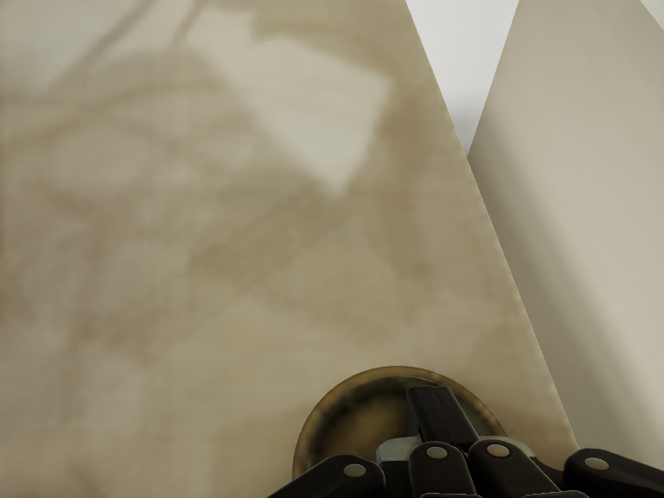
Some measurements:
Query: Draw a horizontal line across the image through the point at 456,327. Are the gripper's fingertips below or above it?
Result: below
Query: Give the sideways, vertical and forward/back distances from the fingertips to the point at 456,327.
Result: 1.2cm right, 2.3cm up, 1.6cm forward
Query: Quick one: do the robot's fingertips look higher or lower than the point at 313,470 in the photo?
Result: higher
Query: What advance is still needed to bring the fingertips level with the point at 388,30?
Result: about 12.1cm
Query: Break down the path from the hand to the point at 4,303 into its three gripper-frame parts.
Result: 12.8cm left, 3.1cm up, 1.8cm forward
